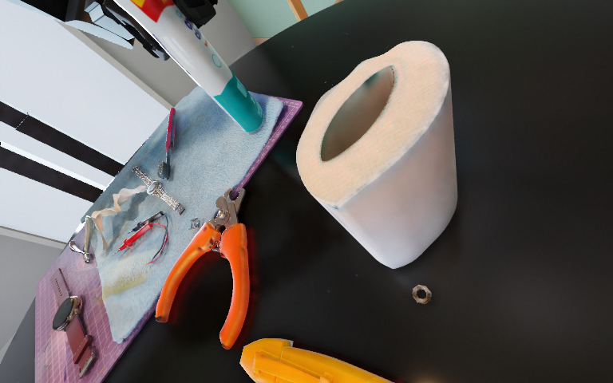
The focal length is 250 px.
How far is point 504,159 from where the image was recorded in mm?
169

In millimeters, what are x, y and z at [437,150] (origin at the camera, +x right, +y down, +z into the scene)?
(54, -17, 104)

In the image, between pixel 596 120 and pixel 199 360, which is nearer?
pixel 596 120

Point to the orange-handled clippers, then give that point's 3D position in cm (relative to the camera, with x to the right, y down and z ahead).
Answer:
[201, 241], at (-10.4, 5.0, 25.3)

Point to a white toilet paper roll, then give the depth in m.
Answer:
(392, 172), 0.093 m

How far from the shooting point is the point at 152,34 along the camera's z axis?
8.70 inches

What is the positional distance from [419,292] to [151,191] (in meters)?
0.361

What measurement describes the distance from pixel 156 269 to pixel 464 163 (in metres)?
0.315

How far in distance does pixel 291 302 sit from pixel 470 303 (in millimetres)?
118

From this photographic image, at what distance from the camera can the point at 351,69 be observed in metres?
0.292

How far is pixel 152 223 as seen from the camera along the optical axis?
321 mm

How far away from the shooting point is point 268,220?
9.66 inches

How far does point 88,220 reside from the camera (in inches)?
16.09

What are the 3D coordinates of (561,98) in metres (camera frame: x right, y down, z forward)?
(0.170, -0.062, 0.169)

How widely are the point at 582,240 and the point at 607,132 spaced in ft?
0.231

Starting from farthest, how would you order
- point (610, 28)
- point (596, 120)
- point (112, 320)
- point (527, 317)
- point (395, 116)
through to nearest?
point (112, 320) > point (610, 28) > point (596, 120) > point (527, 317) > point (395, 116)

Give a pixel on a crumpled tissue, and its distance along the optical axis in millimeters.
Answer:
[105, 212], 345 millimeters

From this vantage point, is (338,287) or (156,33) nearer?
(338,287)

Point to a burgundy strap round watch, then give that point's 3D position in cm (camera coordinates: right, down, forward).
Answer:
(77,341), at (-26.3, 17.2, 29.2)

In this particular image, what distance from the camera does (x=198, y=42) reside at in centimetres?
23.4

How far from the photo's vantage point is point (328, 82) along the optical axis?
0.301m

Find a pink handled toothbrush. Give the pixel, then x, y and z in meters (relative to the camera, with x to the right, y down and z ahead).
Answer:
(161, 170), at (-0.200, -0.029, 0.351)
